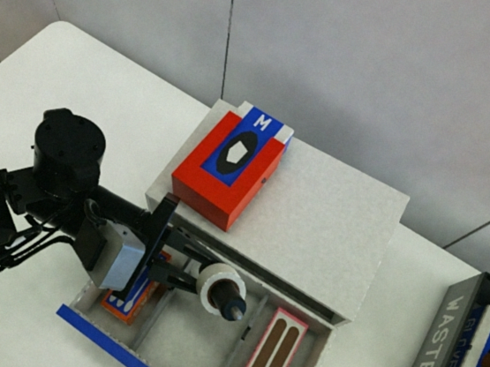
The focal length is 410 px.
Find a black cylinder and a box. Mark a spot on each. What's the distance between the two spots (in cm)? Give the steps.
Black cylinder: at (237, 309), depth ≈ 34.7 cm
Box: at (234, 158), depth ≈ 44.0 cm
Difference in the image plane ≈ 13.5 cm
Depth difference = 44.0 - 34.7 = 9.3 cm
Straight-line distance = sqrt(difference in the image plane^2 + depth difference^2) = sqrt(13.5^2 + 9.3^2) = 16.4 cm
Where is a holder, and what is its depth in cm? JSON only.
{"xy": [222, 198], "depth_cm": 41.3}
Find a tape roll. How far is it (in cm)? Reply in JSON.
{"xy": [226, 273], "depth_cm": 37.8}
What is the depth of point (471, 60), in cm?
37.5
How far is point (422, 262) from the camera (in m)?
0.59
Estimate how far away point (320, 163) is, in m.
0.49
